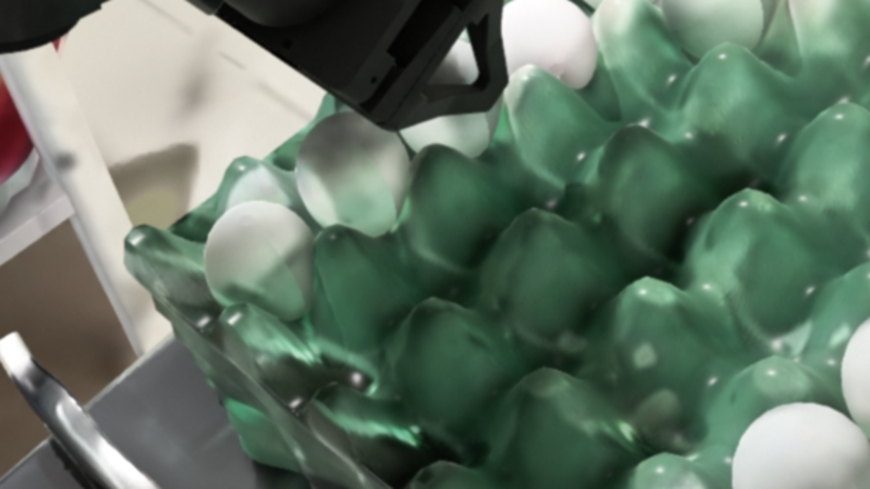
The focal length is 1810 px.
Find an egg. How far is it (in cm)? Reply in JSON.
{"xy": [239, 250], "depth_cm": 63.5}
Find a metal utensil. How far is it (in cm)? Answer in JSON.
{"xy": [48, 402], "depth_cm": 71.7}
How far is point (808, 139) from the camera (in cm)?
63.0
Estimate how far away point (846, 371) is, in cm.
55.2
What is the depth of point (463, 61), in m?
0.667
